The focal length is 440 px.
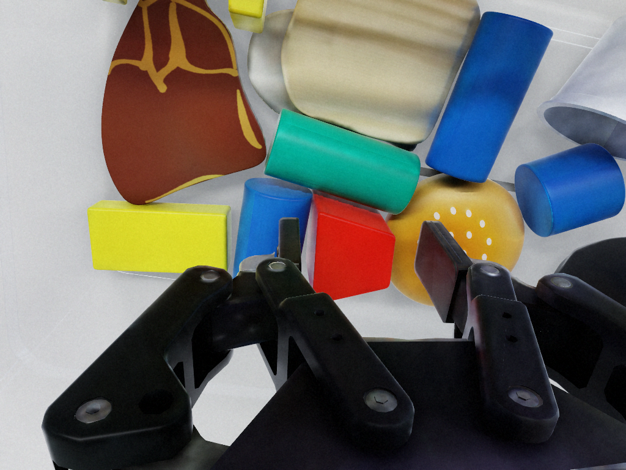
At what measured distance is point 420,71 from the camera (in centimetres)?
17.9

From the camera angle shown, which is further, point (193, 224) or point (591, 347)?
point (193, 224)

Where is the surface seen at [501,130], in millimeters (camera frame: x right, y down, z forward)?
(74, -41, 175)

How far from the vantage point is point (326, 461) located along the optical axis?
2.84 inches

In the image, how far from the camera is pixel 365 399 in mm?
76

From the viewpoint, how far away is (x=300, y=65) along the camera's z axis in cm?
17.5

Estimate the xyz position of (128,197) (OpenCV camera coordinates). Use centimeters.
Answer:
(-8.0, -1.6, 19.4)

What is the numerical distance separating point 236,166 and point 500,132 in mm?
109

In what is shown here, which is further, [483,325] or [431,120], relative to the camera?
[431,120]

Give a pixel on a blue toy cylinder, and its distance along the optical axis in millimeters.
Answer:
[506,79], 165 millimeters

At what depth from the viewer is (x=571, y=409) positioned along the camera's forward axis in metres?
0.086

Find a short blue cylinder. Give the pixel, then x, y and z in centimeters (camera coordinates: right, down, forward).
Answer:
[567,199], at (10.4, -1.4, 18.2)

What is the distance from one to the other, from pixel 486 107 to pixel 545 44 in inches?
1.17

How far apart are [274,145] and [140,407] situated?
0.370ft

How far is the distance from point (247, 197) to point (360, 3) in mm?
86

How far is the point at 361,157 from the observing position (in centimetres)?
17.6

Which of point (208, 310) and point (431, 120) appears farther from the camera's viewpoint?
point (431, 120)

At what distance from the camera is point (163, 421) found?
0.245 feet

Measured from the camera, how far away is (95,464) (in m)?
0.074

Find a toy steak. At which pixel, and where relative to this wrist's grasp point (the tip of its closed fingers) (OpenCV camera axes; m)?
(183,82), offset (-0.069, -0.062, 0.002)

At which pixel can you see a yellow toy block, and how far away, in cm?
(172,228), 19.3 cm
